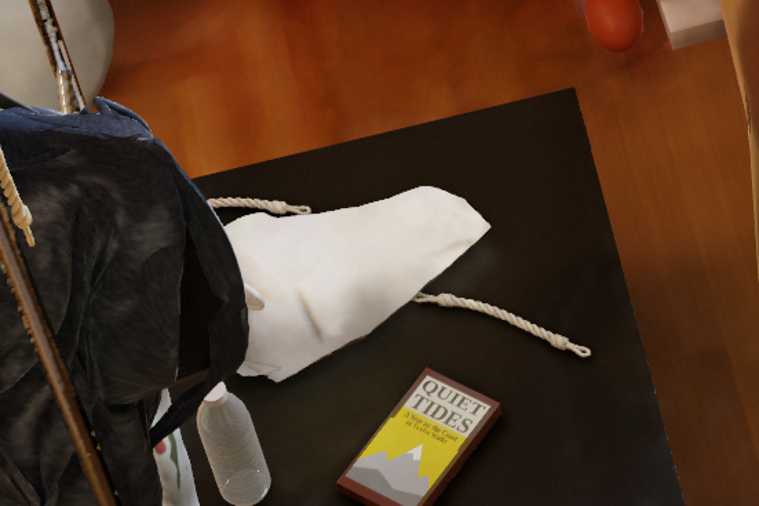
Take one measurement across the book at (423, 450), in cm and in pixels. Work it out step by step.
True span ≈ 10.9 cm
Edge pixels: (384, 420), (455, 475)
Span in pixels = √((455 − 384)² + (475 − 420)²) = 90 px
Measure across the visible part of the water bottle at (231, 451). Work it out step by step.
True span ≈ 6.1 cm
Edge pixels: (208, 460), (258, 441)
Span in pixels = √((258 − 208)² + (460 − 441)²) = 53 px
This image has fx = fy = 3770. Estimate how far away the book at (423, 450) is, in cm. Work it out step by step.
Distance = focal length × true span / span in pixels = 3770 × 10.9 / 90 = 456.6 cm
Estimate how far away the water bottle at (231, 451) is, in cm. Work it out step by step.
Distance = focal length × true span / span in pixels = 3770 × 6.1 / 53 = 433.9 cm
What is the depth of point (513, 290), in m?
4.469
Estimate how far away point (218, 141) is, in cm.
528.8
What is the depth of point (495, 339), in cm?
442.7
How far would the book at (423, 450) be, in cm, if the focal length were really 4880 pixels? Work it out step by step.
Distance = focal length × true span / span in pixels = 4880 × 10.9 / 90 = 591.0 cm
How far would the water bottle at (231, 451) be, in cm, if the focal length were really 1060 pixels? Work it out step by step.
Distance = focal length × true span / span in pixels = 1060 × 6.1 / 53 = 122.0 cm
